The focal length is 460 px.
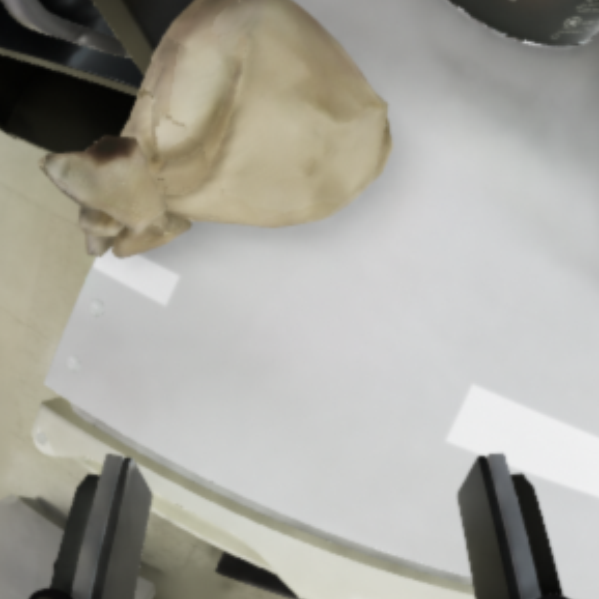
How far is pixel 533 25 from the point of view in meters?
0.224

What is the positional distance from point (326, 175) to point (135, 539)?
0.164 meters

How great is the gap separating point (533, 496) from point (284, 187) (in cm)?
15.7

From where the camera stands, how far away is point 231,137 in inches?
7.45

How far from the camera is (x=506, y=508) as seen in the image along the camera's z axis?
0.285 feet

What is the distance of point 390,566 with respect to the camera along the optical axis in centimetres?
24.2

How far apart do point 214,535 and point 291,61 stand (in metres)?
0.271

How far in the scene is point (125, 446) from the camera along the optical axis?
0.832 ft

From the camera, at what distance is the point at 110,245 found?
0.227m

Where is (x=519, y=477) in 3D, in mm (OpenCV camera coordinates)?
(51, 43, 96)

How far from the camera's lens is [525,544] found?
80 millimetres

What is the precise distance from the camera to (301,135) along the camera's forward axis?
0.630 feet

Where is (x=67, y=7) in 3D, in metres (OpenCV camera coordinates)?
(-0.251, -0.303, 0.379)

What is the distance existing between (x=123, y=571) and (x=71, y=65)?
0.444 meters

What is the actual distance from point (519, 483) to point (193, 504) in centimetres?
19.6

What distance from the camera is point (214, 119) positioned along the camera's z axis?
192 mm

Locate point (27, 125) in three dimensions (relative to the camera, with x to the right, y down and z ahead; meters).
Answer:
(-0.766, -0.469, 1.080)
